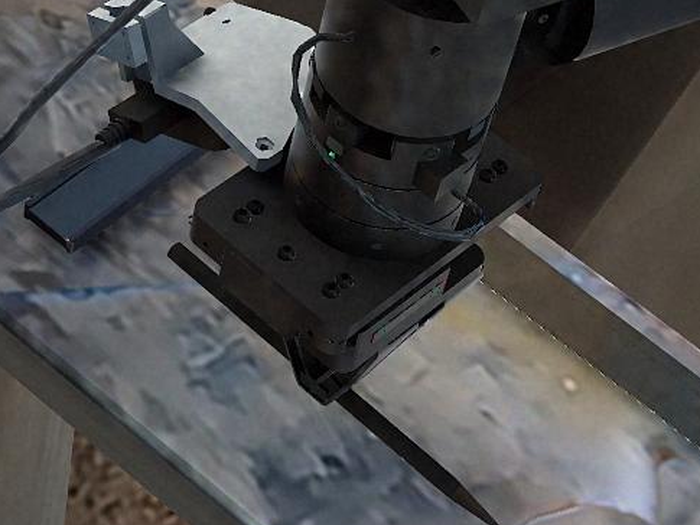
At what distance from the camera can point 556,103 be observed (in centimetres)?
134.5

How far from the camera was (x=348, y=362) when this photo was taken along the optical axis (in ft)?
2.481

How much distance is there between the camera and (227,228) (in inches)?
29.74

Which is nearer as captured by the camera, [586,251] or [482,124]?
[482,124]

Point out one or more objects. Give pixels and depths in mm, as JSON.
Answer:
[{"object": "black pencil", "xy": [458, 495], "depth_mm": 825}]

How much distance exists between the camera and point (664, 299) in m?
1.315

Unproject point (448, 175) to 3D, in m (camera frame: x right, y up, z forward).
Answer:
(0.029, 0.026, 0.723)

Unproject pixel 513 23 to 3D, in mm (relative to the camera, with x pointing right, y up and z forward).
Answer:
(46, 67, 695)

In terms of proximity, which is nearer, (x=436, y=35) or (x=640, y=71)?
(x=436, y=35)

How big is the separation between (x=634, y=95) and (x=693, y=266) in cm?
9.6

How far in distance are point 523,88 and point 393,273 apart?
61.6 centimetres

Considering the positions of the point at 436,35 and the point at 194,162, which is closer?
the point at 436,35

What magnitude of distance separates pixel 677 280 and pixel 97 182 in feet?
1.515

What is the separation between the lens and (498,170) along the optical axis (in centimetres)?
79.0

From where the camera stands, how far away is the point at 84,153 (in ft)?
2.580

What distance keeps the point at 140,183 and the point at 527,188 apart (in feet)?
0.653

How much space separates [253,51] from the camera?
0.798 m

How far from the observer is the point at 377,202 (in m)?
0.711
